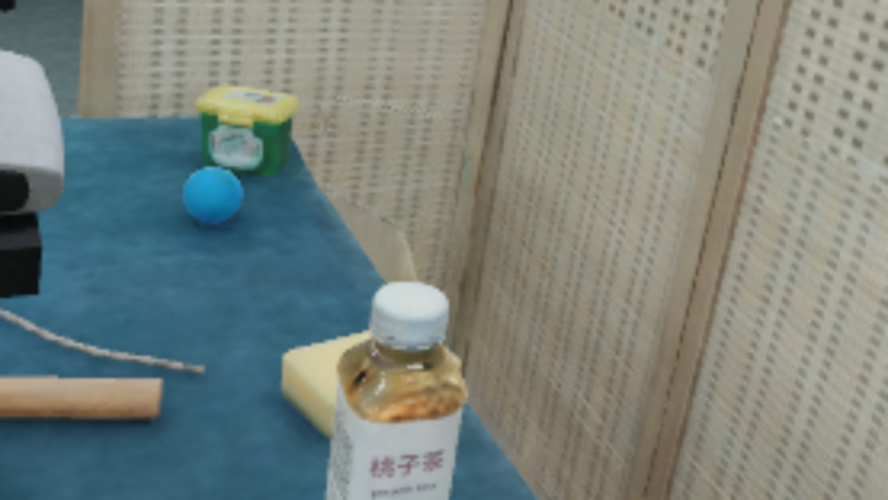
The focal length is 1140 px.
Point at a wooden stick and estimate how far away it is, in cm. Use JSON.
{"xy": [104, 399], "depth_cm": 73.3}
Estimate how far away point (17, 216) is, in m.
0.40
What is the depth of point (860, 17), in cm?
88.1
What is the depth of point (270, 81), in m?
1.33
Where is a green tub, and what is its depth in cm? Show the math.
Location: (235, 142)
Edges: (202, 142), (288, 148)
Apparent size = √((288 − 202)² + (148 − 142)²) = 86 px
Real size ≈ 8.3 cm
Depth = focal length × real size ÷ apparent size = 1140 × 8.3 ÷ 86 = 110.0 cm
